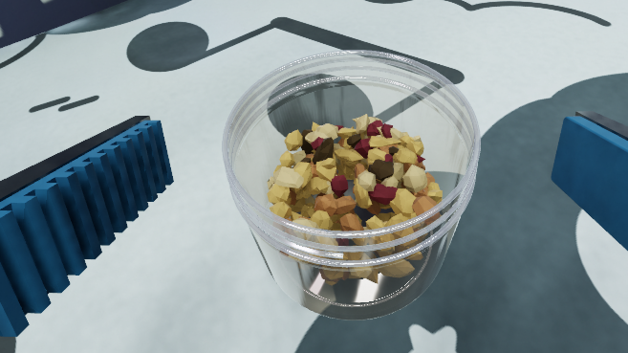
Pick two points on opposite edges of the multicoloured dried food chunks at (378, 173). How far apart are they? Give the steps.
Physical span ~ 2.2 cm
Opposite edges: (363, 207), (387, 154)
Span in pixels = sqrt((387 - 363)**2 + (207 - 154)**2) = 58 px
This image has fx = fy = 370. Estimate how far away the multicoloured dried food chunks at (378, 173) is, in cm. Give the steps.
Depth = focal length * physical span / span in pixels = 370 * 2.2 / 58 = 14.0 cm
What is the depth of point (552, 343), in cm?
12.9
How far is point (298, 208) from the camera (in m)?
0.152
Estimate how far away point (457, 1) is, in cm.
28.6
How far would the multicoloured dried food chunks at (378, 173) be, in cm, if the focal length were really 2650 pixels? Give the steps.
Depth = focal length * physical span / span in pixels = 2650 * 2.2 / 58 = 100.5 cm
